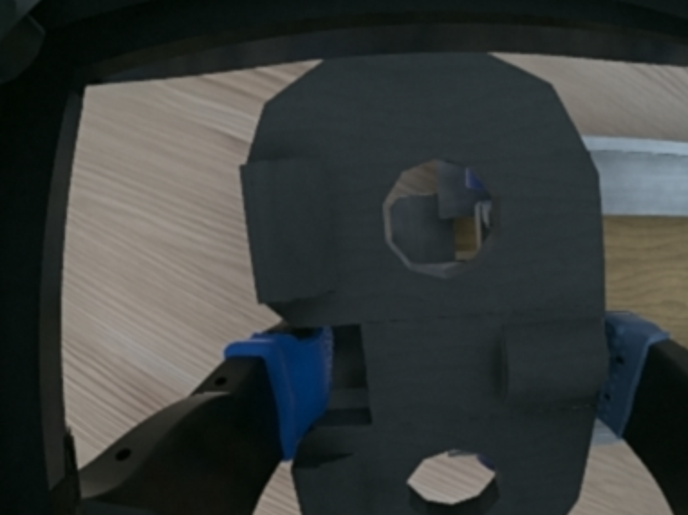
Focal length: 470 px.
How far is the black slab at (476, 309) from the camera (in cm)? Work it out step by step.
Real size ~ 7.2 cm
Opposite edges: (295, 328), (604, 297)
Size in pixels = sqrt((604 - 295)**2 + (328 - 297)**2) = 311 px
Depth = focal length * real size / size in pixels = 470 * 7.2 / 311 = 10.9 cm
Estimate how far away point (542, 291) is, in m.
0.103
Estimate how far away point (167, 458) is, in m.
0.065
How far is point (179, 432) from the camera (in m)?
0.069
